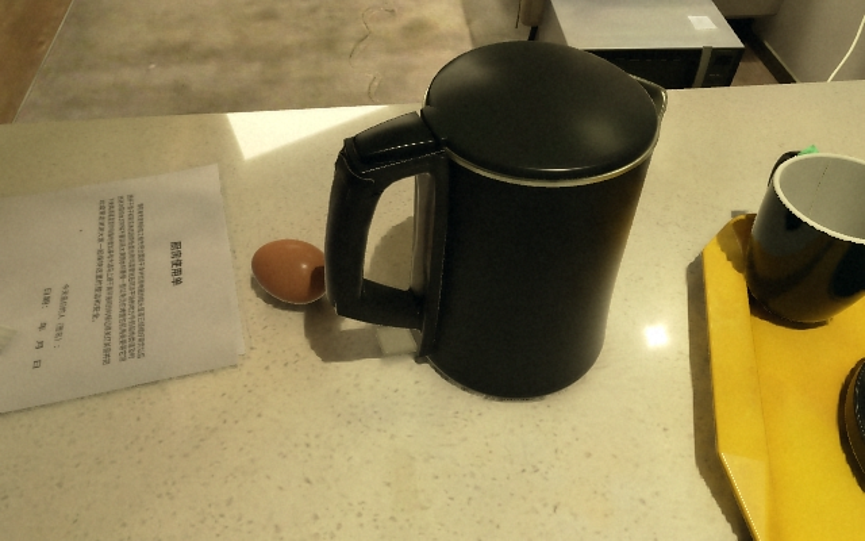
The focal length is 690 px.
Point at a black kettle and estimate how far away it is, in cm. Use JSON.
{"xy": [499, 115], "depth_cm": 34.5}
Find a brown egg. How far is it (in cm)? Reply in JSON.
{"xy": [298, 277], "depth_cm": 47.3}
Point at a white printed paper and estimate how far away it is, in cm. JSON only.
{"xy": [68, 294], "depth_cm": 50.3}
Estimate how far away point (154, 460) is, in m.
0.42
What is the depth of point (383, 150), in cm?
33.6
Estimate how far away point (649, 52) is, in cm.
185.3
